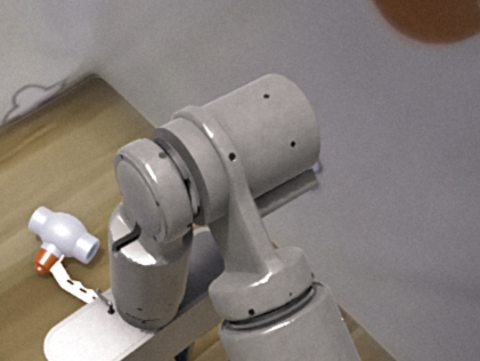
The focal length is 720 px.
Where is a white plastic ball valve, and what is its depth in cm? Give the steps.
Position in the image: (56, 232)
Edge pixels: (53, 272), (83, 226)
Size in pixels = √((83 - 53)² + (272 - 226)²) = 55 px
Actual size ≈ 5.7 cm
Distance from the camera = focal length · actual size / size in pixels = 720 · 5.7 / 55 = 74.6 cm
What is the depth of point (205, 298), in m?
0.52
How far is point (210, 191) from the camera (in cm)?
37.7
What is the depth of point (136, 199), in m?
0.39
